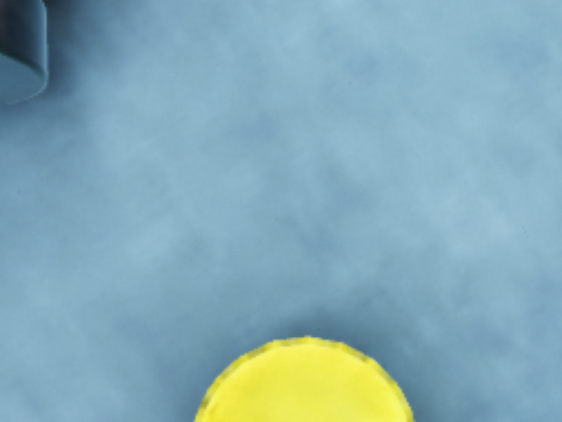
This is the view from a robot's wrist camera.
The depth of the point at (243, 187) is 166 millimetres.
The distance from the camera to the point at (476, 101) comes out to 164 millimetres.
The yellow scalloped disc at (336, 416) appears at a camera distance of 160 millimetres.
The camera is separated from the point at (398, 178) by 164 millimetres.
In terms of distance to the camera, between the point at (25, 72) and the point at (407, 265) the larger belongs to the point at (407, 265).
